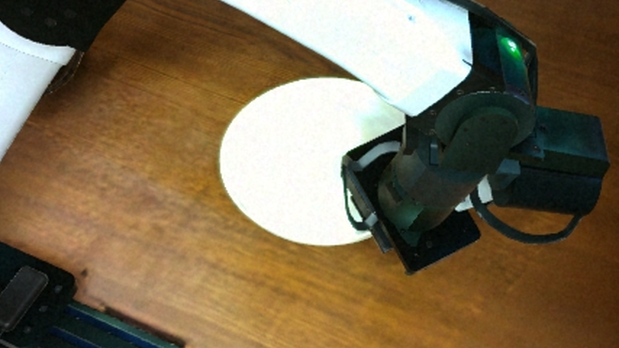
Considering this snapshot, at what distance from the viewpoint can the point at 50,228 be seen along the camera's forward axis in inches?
33.00

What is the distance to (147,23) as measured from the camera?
0.98 m

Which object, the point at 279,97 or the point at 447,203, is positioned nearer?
the point at 447,203

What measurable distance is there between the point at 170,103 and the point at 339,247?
229 millimetres

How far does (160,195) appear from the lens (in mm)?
854

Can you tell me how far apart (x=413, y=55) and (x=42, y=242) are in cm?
43.6

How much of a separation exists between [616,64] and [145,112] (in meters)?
0.45

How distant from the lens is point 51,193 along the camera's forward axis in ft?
2.82

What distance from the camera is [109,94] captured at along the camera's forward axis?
92.8cm

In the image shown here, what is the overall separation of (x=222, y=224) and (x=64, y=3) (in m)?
0.38

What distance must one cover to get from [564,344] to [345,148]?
255 millimetres

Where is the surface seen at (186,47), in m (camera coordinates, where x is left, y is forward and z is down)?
(0.123, 0.962, -0.127)

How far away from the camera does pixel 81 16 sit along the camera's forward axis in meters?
0.48

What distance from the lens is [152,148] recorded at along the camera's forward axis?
2.907 ft

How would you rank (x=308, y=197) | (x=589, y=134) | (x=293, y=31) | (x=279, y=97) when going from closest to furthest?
(x=293, y=31), (x=589, y=134), (x=308, y=197), (x=279, y=97)

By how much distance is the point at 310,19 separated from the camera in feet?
1.67

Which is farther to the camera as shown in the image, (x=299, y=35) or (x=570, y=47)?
(x=570, y=47)

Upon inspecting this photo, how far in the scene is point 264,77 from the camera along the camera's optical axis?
0.93 metres

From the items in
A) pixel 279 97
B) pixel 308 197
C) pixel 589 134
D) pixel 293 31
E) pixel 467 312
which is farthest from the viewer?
pixel 279 97

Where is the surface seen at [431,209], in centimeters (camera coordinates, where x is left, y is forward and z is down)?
(-8.3, 66.0, 2.4)

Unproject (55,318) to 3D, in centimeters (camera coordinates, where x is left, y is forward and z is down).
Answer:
(19.5, 74.4, 11.1)

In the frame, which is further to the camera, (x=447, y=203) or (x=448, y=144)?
(x=447, y=203)

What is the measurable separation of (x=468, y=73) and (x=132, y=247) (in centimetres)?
39.6
